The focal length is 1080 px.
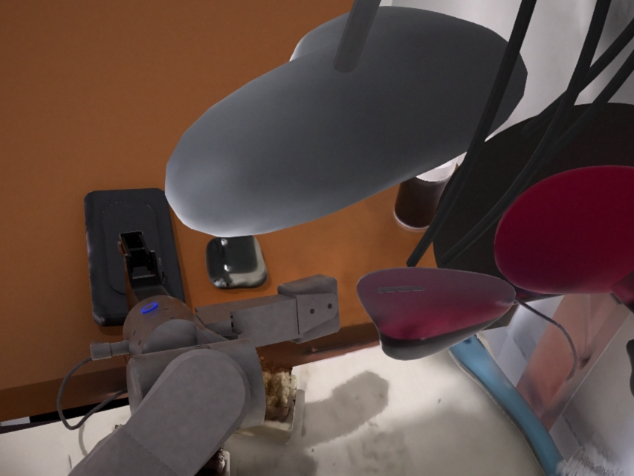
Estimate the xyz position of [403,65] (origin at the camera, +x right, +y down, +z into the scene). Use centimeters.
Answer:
(5.5, -11.0, 68.4)

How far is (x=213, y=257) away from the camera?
1.033 meters

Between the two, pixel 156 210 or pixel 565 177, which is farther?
pixel 156 210

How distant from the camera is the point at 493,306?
75.1 centimetres

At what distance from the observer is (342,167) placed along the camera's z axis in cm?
65.7

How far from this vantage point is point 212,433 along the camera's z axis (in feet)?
2.186

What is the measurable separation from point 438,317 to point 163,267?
1.172ft

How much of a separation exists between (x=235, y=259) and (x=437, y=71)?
1.298ft

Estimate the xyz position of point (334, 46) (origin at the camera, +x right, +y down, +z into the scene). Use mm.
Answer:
(12, -124, 699)

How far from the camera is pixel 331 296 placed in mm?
860

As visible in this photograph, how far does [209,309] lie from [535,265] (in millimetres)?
250

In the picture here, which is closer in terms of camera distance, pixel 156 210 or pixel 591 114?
pixel 591 114

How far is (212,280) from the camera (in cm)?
102.4

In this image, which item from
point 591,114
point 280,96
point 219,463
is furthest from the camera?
point 219,463

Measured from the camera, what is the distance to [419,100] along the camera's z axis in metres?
0.677

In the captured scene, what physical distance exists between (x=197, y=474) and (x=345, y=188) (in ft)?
1.127

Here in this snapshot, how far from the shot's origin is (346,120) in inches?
25.85

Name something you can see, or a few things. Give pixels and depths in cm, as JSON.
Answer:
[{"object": "thin cord", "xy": [534, 311], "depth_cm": 80.3}, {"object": "magenta grey oval shell", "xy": [412, 323], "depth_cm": 72.6}, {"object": "black earbud case", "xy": [231, 255], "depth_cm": 103.3}, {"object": "blue long handled brush", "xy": [511, 407], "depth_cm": 99.0}]
